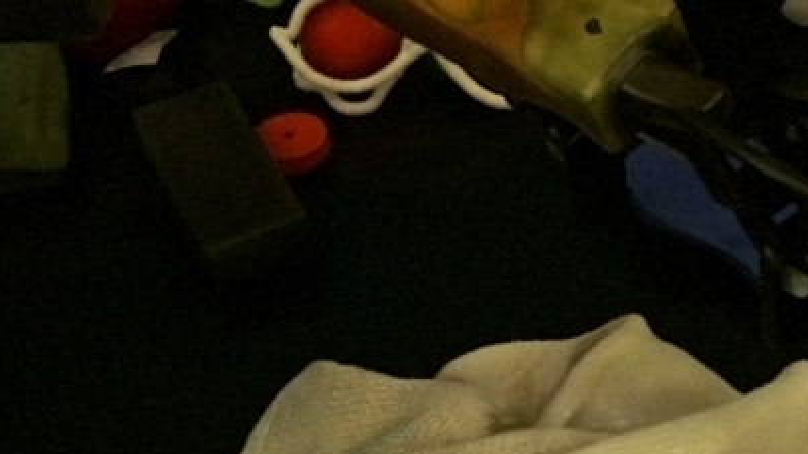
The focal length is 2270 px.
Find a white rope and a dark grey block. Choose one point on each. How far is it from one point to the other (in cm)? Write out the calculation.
White rope: pixel (388, 79), depth: about 107.6 cm
Dark grey block: pixel (209, 200), depth: about 101.0 cm
Offset across the image: about 9.8 cm
Depth offset = 107.6 - 101.0 = 6.6 cm
Distance = sqrt(offset across the image^2 + depth offset^2) = sqrt(9.8^2 + 6.6^2) = 11.8 cm
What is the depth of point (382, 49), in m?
1.085
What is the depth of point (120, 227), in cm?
104.6
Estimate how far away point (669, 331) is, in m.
0.953
